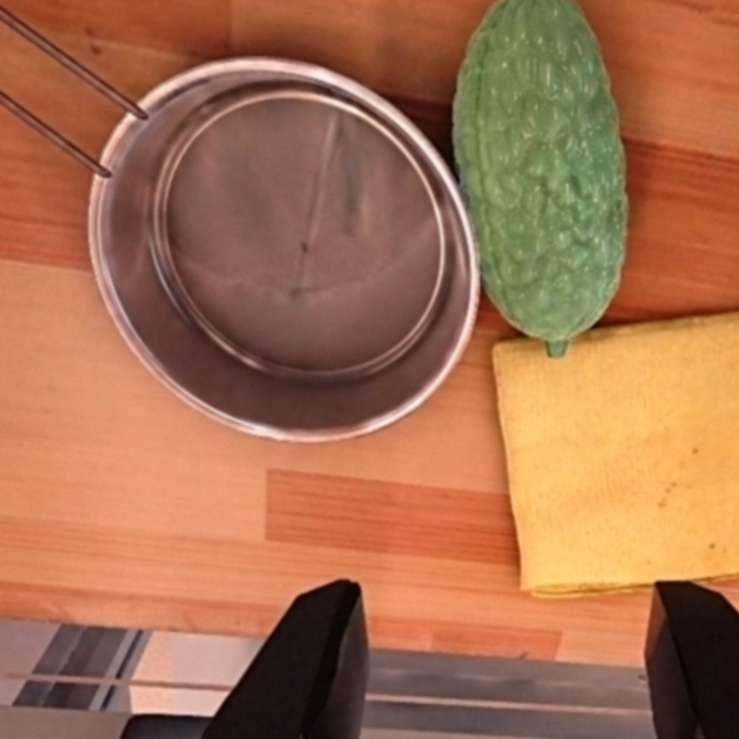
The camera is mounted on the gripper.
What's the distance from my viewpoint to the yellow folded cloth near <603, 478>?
0.251m
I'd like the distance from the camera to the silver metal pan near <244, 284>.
0.241m
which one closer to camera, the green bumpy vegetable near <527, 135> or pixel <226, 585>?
the green bumpy vegetable near <527, 135>
